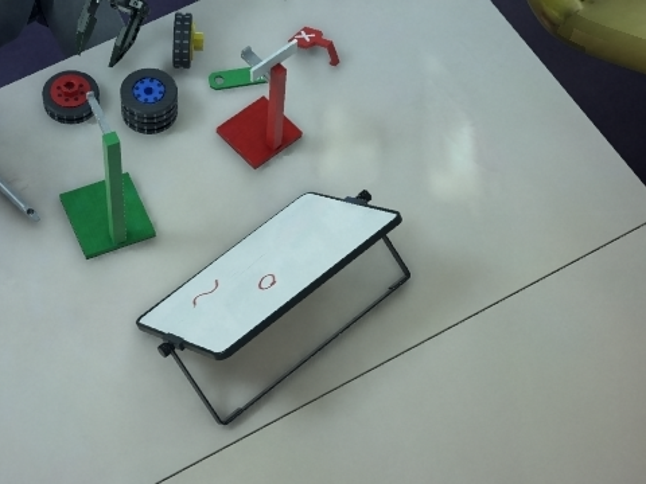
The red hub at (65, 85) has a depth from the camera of seven feet.
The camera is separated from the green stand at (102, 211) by seven feet.
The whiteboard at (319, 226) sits seven feet from the camera.
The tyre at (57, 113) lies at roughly seven feet from the camera.
